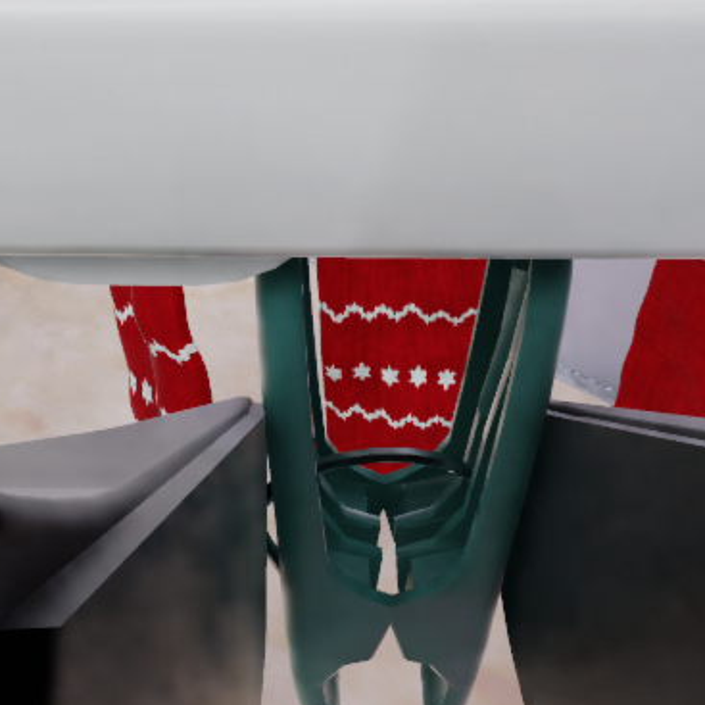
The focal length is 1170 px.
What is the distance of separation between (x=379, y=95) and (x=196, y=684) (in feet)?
0.100

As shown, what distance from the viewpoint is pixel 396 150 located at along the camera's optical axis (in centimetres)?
5.8

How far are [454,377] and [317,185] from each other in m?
0.469

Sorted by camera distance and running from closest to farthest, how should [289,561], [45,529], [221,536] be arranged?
[45,529]
[221,536]
[289,561]

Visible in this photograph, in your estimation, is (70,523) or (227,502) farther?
(227,502)

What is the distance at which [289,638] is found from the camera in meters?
0.092

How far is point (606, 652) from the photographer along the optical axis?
0.065 m

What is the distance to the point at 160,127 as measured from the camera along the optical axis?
57 mm

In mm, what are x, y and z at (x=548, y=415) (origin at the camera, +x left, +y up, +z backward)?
(-12, -4, -75)

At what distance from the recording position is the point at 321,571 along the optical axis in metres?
0.084

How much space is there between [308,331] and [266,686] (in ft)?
1.709

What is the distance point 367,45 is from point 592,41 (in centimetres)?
1.0

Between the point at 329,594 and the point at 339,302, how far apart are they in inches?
16.30

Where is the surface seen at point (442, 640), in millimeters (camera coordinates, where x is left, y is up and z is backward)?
(-7, -22, -91)

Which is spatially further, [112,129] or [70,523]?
[112,129]

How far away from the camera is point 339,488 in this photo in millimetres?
95

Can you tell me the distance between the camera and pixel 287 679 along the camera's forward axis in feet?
1.902

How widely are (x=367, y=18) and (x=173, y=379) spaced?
424mm

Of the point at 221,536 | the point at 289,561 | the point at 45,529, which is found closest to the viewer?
the point at 45,529

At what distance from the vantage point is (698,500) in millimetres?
52

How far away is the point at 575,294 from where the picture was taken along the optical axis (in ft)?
2.275

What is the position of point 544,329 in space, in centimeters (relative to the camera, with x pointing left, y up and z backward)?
(-1.1, 0.1, -6.9)

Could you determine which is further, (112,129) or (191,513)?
(112,129)
